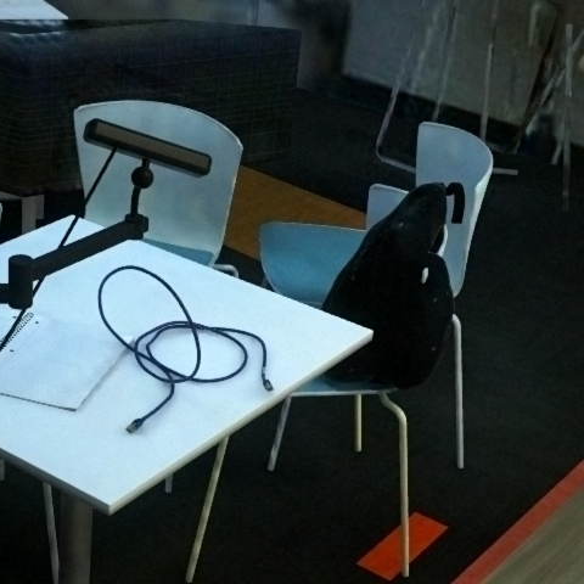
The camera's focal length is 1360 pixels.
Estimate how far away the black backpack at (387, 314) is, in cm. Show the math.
True size ≈ 38.3 cm
Endpoints: (381, 383), (398, 204)
Size in the image = √((398 - 381)² + (383 - 204)²) = 180 px
Distance = focal length · true size / size in the image = 1360 · 38.3 / 180 = 289.4 cm
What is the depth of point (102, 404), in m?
2.252
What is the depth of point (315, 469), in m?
3.411
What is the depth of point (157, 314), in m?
2.554
